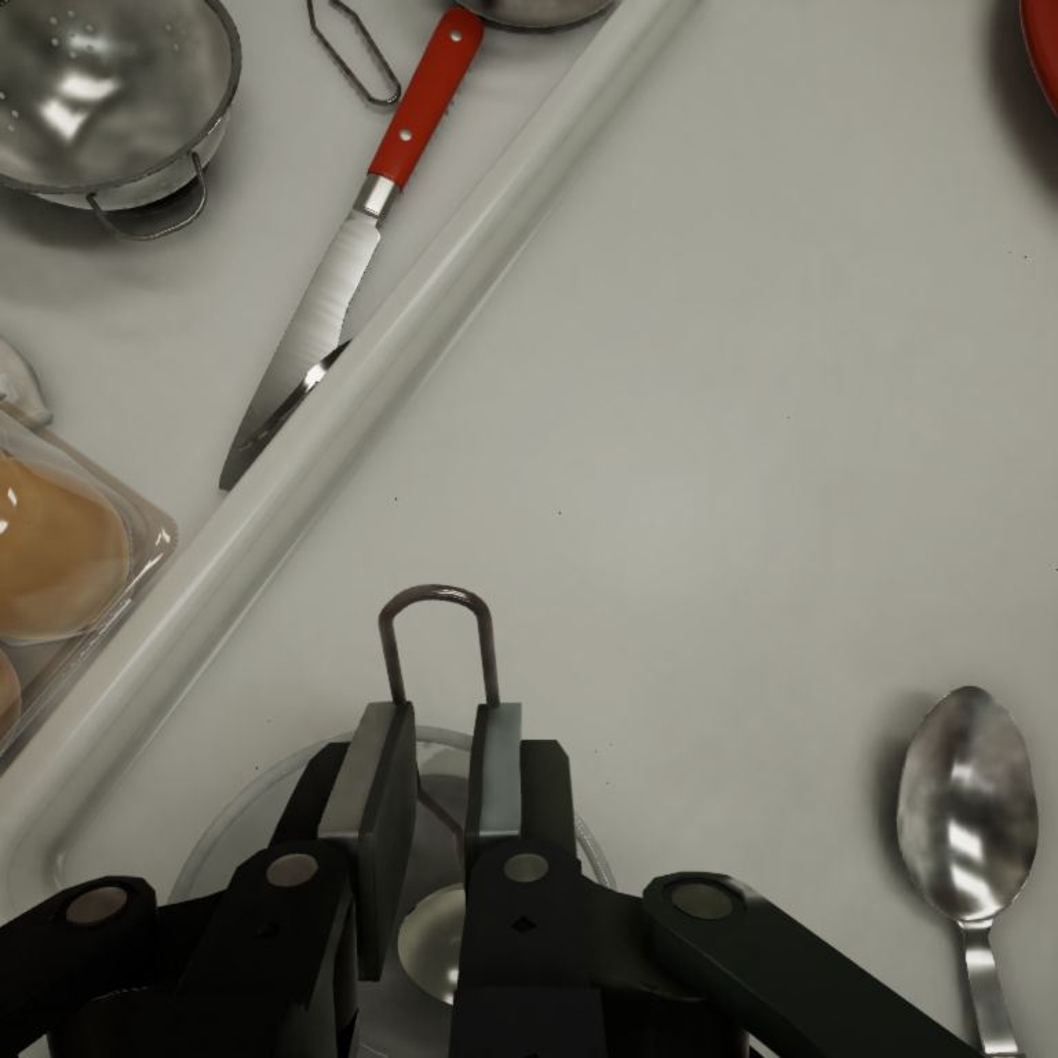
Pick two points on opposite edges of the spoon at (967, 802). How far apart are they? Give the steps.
Real size: about 7.8 cm
Edge pixels: (967, 686), (967, 982)
Size in pixels = 982 - 686 = 296 px
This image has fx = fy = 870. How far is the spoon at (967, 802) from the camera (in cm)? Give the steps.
Depth = focal length * real size / size in pixels = 870 * 7.8 / 296 = 22.9 cm
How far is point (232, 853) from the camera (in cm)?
16.5
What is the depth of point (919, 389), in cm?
29.5
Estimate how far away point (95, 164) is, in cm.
31.3
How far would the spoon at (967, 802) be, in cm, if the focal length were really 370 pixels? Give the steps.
Depth = focal length * real size / size in pixels = 370 * 7.8 / 296 = 9.8 cm
